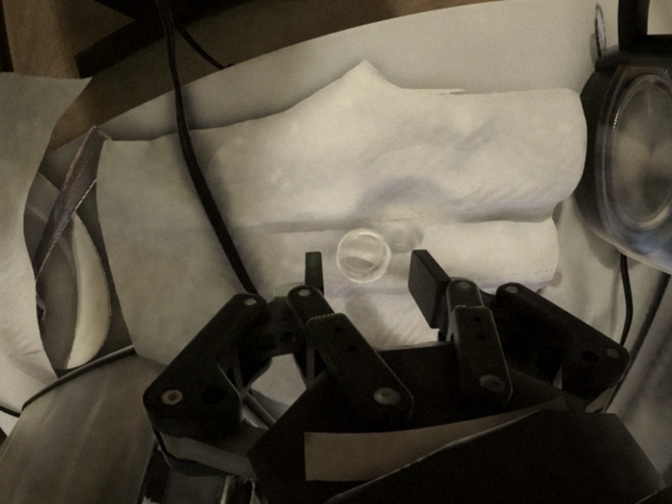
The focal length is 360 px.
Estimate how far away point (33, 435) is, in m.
0.165
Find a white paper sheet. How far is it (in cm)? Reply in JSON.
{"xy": [10, 135], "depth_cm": 18.0}
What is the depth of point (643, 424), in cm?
19.0
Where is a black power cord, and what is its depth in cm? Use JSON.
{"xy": [207, 199], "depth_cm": 19.3}
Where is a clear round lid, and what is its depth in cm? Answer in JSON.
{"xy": [363, 242], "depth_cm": 19.8}
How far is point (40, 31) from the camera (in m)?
0.791
